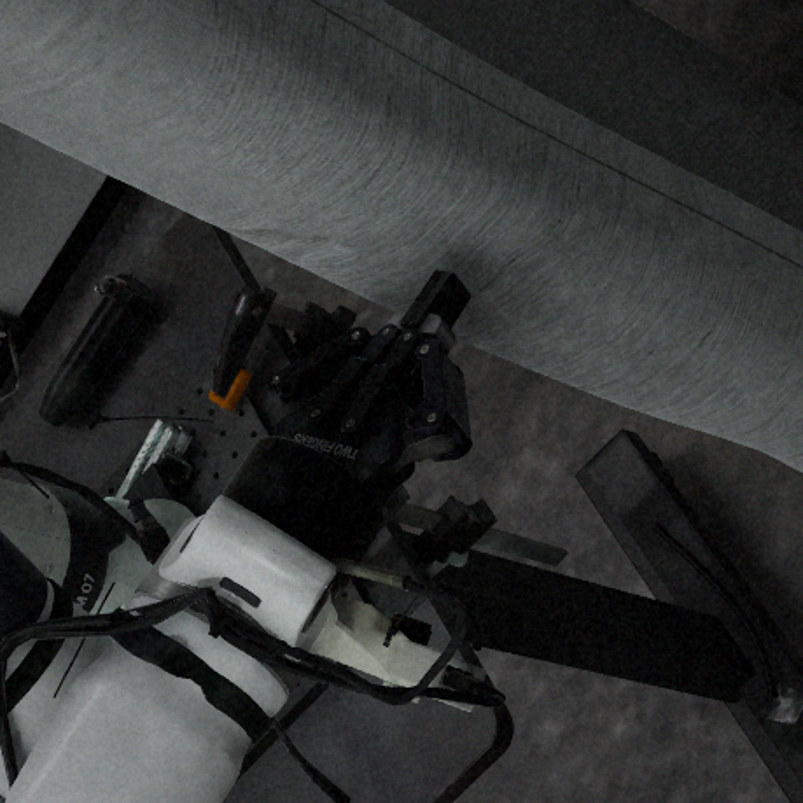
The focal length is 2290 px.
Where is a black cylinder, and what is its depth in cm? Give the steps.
Pixel: (65, 380)
Edges: (41, 417), (134, 278)
Apparent size = sqrt((134 - 41)^2 + (417 - 278)^2) = 167 px
True size: about 15.3 cm
Depth = focal length * true size / apparent size = 2290 * 15.3 / 167 = 209.8 cm
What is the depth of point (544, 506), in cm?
278.2
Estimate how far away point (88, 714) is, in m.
1.04
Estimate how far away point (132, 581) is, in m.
1.80
